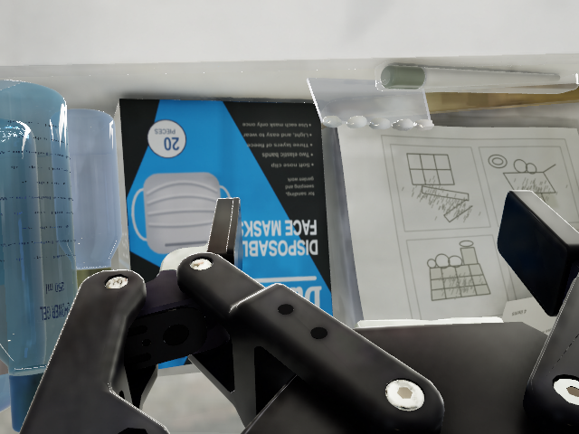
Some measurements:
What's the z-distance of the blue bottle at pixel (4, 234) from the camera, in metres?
0.244 m.
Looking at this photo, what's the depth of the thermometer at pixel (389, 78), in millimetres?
262 mm.
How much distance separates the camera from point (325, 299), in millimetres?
341 mm.
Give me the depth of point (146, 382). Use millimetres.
115 mm.
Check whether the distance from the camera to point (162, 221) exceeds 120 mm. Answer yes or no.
Yes.
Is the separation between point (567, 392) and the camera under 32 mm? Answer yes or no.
No.
